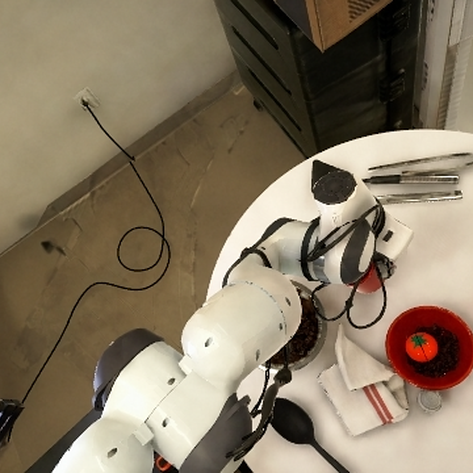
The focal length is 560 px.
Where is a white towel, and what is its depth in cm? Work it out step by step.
Position in the image: (348, 388)
Endpoints: (327, 396), (383, 364)
Span in the image = sqrt((383 - 327)**2 + (396 - 364)**2) = 64 px
Real span ~ 13.1 cm
Distance = focal length * real span / span in the image = 560 * 13.1 / 64 = 114.6 cm
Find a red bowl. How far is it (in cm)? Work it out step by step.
Position in the image: (407, 322)
Endpoints: (430, 306), (430, 390)
Span in the image = 390 - 306 = 84 px
Real span ~ 16.2 cm
Distance = focal length * real span / span in the image = 560 * 16.2 / 84 = 108.0 cm
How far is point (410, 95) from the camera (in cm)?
178.7
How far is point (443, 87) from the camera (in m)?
1.651
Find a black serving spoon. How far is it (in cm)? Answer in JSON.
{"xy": [285, 426], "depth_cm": 118.1}
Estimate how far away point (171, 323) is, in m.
2.135
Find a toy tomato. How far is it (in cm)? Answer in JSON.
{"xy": [430, 350], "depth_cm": 109.1}
